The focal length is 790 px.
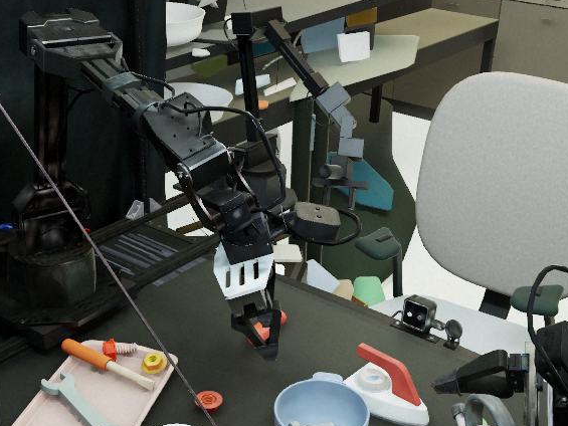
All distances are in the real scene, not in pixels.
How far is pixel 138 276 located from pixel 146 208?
0.792 feet

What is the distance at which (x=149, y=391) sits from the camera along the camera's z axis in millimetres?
1076

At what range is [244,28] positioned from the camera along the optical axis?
4.695 feet

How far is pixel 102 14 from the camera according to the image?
133.7 cm

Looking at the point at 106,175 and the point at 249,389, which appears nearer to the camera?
the point at 249,389

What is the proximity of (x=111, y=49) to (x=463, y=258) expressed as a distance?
1125 mm

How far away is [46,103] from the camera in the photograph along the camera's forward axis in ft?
3.49

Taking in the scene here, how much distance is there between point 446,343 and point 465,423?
0.28 meters

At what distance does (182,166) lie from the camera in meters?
0.78

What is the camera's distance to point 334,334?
4.018 feet

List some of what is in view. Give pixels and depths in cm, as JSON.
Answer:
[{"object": "blue container", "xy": [350, 405], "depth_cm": 102.1}, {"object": "toy screwdriver", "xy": [73, 348], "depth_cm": 111.3}, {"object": "toy wrench", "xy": [76, 405], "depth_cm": 101.9}]

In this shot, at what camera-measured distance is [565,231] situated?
168.4 cm

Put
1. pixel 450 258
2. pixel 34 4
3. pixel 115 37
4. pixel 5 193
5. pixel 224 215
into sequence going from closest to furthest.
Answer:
pixel 224 215, pixel 115 37, pixel 34 4, pixel 5 193, pixel 450 258

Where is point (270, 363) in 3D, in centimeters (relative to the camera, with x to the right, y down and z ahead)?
(-1.9, 21.9, 114.9)

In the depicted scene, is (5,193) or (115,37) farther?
(5,193)

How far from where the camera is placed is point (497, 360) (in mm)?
743

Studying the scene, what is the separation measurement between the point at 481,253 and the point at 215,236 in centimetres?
67.0

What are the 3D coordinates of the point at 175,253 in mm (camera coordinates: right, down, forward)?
(-192, 72, 1399)
